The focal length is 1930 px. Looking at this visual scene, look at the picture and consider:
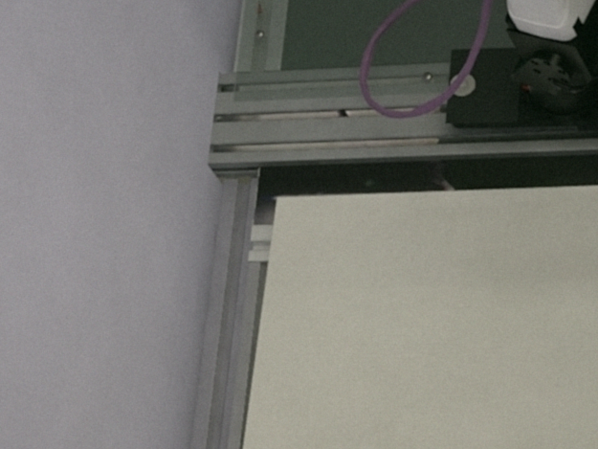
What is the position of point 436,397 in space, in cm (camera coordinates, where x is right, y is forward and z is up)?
(11.0, 154.1, -13.8)

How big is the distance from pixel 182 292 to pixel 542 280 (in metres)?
0.302

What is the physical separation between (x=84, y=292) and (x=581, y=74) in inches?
16.24

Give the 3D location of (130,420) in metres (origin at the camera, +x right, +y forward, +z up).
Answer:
(-0.130, 1.507, -0.152)

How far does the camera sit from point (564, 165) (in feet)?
5.271

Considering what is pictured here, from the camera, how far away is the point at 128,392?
1504 mm

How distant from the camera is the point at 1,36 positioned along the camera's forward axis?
4.278ft

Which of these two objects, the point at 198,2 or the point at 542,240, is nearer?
the point at 542,240

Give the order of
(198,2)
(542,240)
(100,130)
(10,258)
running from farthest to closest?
(198,2) > (542,240) > (100,130) > (10,258)

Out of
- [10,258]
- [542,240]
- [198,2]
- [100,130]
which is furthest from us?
[198,2]

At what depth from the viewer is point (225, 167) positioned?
169.7 cm

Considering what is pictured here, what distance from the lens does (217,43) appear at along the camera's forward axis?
1.728 meters

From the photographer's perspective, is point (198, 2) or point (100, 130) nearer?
point (100, 130)

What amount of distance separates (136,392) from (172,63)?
0.929 ft

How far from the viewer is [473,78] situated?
1.615 meters

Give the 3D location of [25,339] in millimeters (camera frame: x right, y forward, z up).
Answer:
(-187, 1328, -78)

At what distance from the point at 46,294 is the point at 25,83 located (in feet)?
0.487

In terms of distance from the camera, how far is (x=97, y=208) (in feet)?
4.770

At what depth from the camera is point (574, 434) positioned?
1497 millimetres

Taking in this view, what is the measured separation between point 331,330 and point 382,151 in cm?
16.7

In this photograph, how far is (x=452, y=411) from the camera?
153.2 centimetres

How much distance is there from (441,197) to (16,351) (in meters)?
0.443

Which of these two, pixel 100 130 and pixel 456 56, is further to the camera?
pixel 456 56
